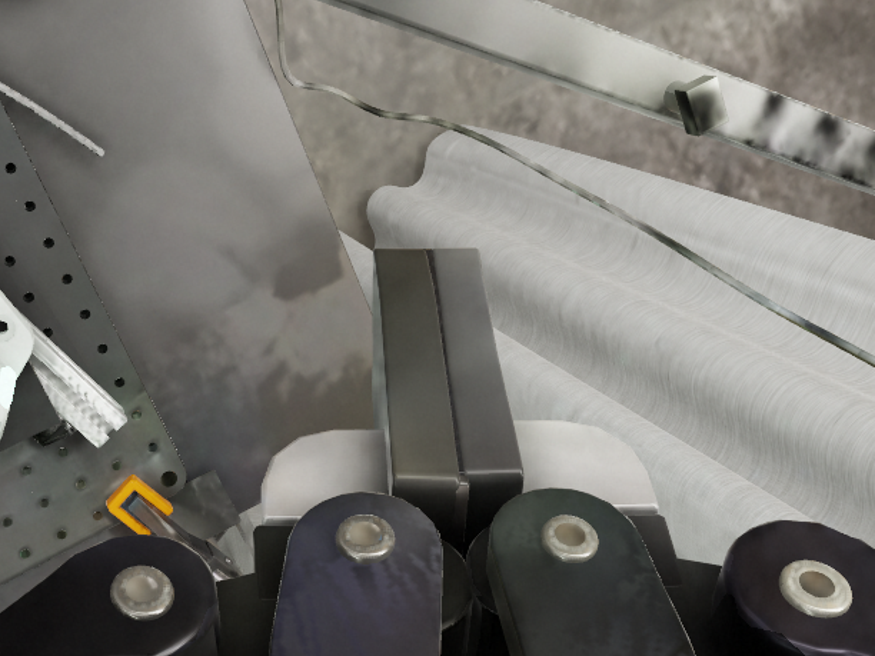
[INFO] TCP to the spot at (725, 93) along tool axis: 23.8 cm
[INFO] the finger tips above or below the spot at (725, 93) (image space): below
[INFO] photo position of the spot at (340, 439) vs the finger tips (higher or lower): lower
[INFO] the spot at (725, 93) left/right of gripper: right
